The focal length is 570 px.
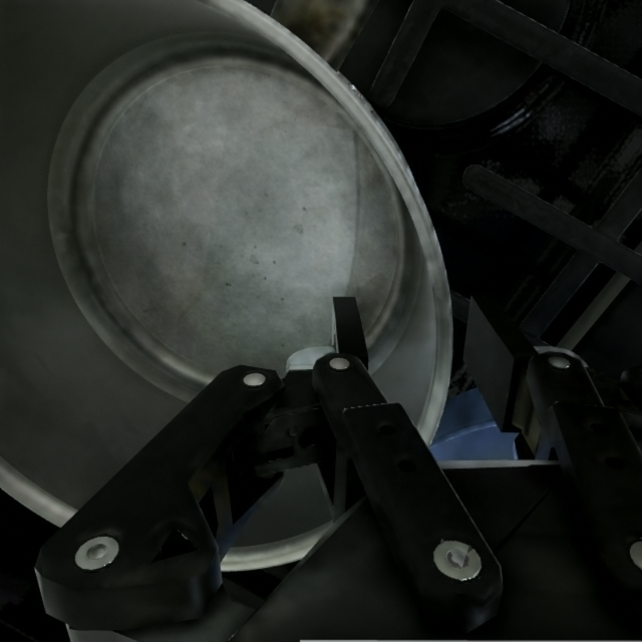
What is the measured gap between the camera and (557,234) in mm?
227

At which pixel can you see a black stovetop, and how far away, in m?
(630, 90), 0.201 m

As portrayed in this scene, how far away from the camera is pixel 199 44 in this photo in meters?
0.216

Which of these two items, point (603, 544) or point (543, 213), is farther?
point (543, 213)

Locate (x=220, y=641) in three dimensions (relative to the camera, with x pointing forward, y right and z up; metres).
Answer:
(0.076, -0.013, -0.042)

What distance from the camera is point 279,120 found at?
0.741ft

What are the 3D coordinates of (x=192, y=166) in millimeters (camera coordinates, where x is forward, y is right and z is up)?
(242, -55, 66)

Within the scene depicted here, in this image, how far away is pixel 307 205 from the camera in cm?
23.8

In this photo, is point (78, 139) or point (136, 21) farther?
point (78, 139)

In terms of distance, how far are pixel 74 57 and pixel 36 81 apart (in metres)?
0.016

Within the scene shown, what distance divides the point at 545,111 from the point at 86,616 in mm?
269

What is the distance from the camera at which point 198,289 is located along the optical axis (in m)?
0.267

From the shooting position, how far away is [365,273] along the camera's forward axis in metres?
0.244

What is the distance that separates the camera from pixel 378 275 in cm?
24.3

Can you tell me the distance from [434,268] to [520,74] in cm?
14.2

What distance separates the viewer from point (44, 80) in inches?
8.02

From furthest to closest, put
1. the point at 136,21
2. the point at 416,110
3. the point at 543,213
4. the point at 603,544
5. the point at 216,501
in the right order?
the point at 416,110
the point at 543,213
the point at 136,21
the point at 216,501
the point at 603,544

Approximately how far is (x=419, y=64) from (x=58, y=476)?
0.224m
